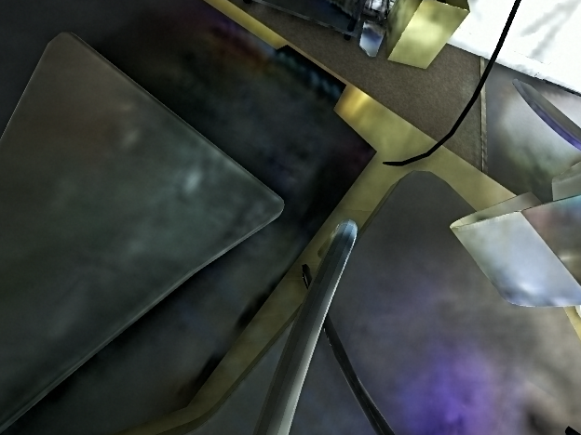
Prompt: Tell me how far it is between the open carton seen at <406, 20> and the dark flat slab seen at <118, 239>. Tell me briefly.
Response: 155 cm

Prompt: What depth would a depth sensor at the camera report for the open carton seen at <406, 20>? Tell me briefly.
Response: Depth: 119 cm.

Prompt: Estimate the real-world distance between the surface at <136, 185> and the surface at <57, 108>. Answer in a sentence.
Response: It comes to 6 cm.

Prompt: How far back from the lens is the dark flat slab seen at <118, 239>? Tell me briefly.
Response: About 13 cm.

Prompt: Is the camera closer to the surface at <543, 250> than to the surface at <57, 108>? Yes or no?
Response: yes

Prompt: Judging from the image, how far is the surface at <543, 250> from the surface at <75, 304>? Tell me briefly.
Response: Looks like 18 cm.

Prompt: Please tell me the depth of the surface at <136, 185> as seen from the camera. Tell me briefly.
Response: Approximately 13 cm.

